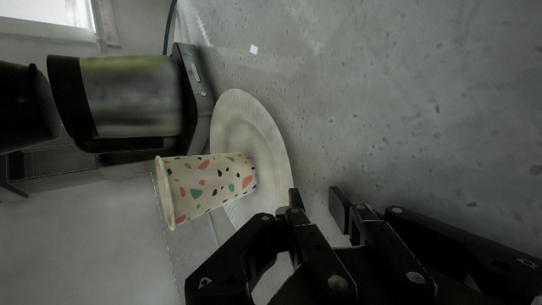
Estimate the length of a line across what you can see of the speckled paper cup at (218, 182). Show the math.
Actual size: about 13.2 cm
Edge pixels: (160, 193), (256, 176)
Size in pixels = sqrt((256 - 160)^2 + (193 - 176)^2) = 97 px
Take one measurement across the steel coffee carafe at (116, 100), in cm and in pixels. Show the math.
Actual size: about 15.5 cm
Edge pixels: (116, 55), (116, 152)
Size in pixels = 152 - 55 = 97 px
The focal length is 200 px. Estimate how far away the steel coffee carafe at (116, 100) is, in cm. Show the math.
Distance = focal length * actual size / size in pixels = 200 * 15.5 / 97 = 32.0 cm
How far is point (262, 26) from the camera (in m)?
0.216
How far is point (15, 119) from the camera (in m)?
0.256
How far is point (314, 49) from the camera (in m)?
0.166
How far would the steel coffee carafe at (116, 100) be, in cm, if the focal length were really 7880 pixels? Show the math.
Distance = focal length * actual size / size in pixels = 7880 * 15.5 / 97 = 1259.2 cm
